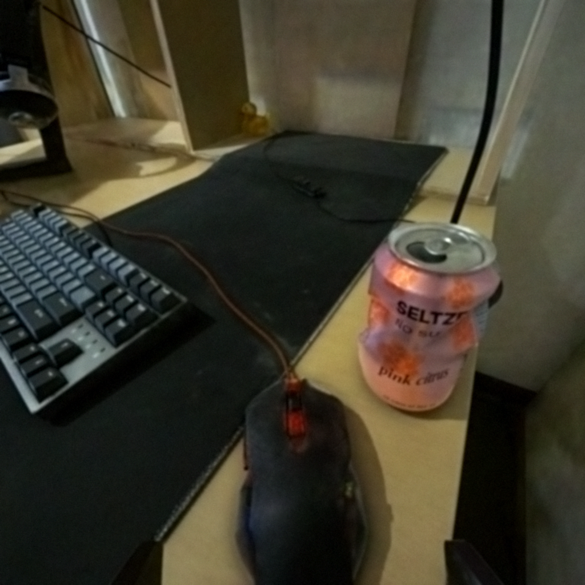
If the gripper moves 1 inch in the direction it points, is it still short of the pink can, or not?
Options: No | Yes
Yes

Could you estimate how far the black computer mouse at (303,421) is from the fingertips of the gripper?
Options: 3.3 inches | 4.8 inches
3.3 inches

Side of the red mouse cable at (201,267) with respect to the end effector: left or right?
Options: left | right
left

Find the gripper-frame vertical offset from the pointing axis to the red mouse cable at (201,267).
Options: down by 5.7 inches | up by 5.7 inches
up by 5.7 inches

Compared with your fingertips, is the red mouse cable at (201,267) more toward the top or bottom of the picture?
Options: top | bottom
top

